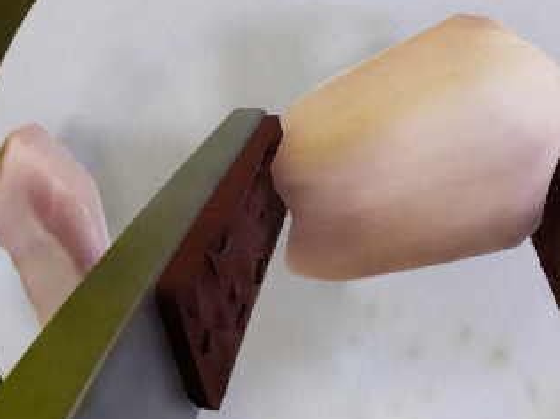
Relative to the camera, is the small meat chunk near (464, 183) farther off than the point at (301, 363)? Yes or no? no
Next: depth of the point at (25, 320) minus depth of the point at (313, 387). 2.4 cm
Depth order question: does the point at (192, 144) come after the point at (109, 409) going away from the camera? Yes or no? yes
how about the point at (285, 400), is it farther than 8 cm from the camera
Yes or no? yes
